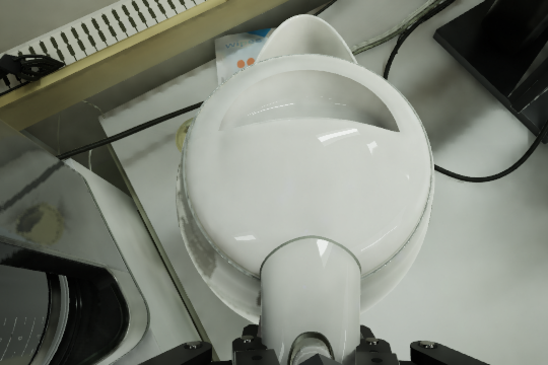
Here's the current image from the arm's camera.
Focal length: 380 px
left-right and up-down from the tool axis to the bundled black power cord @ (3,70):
0.301 m left; 0.205 m up.
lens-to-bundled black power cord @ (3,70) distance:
0.386 m.
